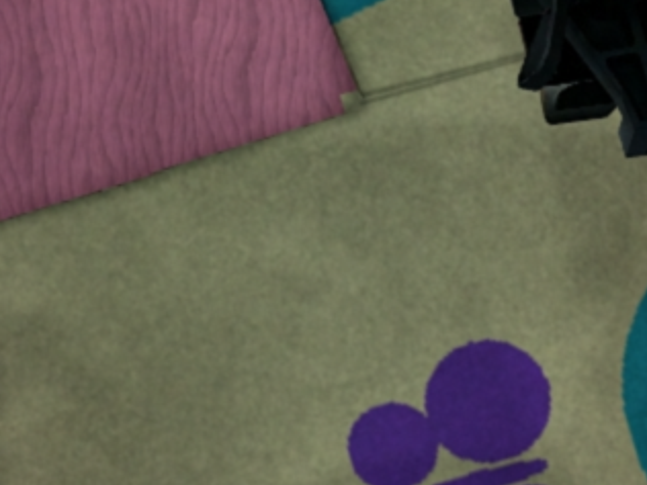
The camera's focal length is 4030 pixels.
1. pixel x=635, y=68 vs pixel x=64, y=129, which is further away
Format: JSON
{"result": "pixel x=64, y=129"}
2. Compute the depth of pixel x=334, y=301 in camera coordinates. Measure in m. No need to be exact. Format: JSON
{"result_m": 1.4}
3. how far away is pixel x=207, y=459 from the camera in this shot
Measure in m. No need to be exact. Format: JSON
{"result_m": 1.4}
4. Depth estimate for pixel x=291, y=140, please. Measure in m. No need to be exact. Format: JSON
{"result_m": 1.5}
